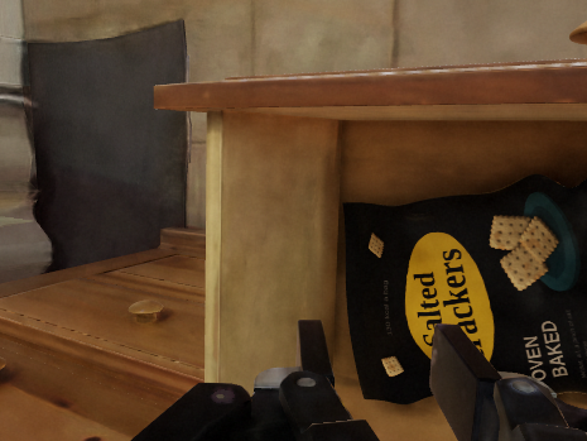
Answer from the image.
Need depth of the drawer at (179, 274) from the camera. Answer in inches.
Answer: 36.7 inches
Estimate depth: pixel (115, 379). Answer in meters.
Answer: 0.535 meters
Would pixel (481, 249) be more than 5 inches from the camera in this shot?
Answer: yes
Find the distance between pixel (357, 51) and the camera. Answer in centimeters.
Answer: 101.3 centimeters
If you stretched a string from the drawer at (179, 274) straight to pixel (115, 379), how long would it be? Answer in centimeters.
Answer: 40.2 centimeters
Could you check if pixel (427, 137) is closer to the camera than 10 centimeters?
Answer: no
